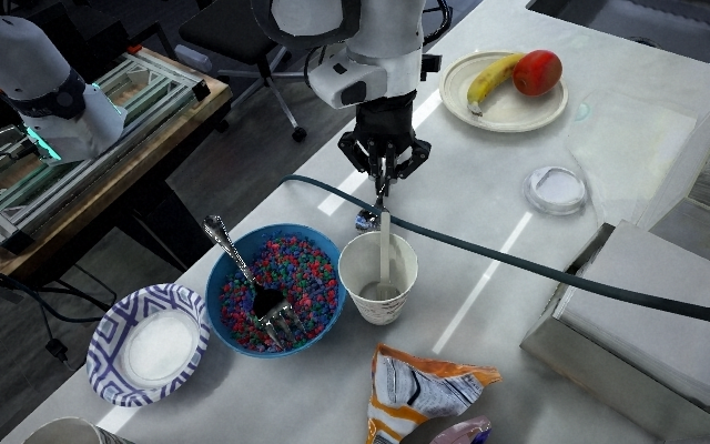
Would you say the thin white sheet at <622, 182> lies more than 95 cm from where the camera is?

no

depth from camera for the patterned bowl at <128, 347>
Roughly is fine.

around 51 cm

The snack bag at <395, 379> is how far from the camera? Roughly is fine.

around 41 cm

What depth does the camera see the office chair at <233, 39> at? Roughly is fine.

around 161 cm

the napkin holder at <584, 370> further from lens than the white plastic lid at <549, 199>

no

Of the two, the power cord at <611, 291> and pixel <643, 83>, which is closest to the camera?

the power cord at <611, 291>

